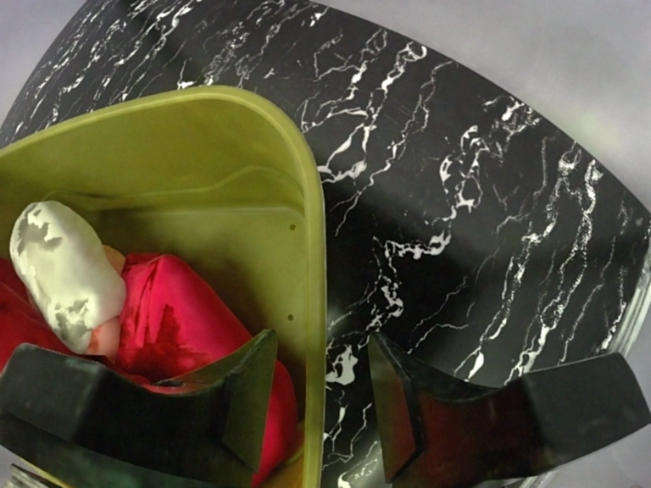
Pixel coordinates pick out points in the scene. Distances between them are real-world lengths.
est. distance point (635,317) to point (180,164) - 56.3 cm.
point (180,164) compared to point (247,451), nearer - Point (247,451).
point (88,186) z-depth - 27.0 cm.
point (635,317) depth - 28.7 cm.
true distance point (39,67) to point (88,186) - 51.4 cm.
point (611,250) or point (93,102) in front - Point (611,250).
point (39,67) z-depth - 42.5 cm.
